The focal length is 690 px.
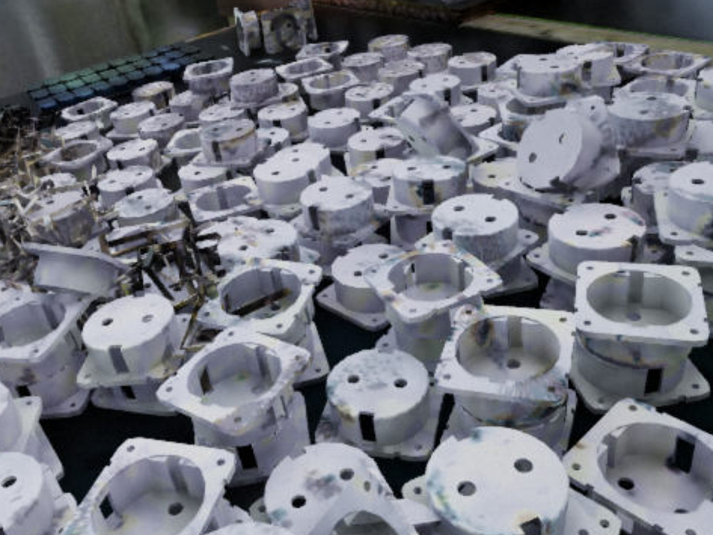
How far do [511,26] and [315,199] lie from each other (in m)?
0.453

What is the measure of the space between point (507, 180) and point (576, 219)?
0.052 m

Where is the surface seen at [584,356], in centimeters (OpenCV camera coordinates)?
(9.0, 3.5, 28.3)

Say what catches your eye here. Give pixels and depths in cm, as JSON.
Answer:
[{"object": "white socket block", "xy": [620, 443], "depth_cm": 24.8}]

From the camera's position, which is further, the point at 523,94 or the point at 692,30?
the point at 692,30

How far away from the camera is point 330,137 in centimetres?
51.5

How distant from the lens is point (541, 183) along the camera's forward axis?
13.67 inches

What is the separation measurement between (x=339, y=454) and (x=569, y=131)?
0.631ft

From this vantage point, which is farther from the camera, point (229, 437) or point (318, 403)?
point (318, 403)

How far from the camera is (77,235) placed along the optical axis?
1.337 ft

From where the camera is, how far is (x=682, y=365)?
10.81 inches

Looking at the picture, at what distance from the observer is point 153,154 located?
523mm

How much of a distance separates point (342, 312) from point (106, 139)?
361 mm

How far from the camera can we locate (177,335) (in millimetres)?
306

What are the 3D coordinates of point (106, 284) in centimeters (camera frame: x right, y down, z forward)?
(-12.1, 0.8, 32.6)

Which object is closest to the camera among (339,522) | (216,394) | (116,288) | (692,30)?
(339,522)

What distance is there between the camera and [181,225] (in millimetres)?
366

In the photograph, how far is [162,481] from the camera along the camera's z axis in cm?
23.8
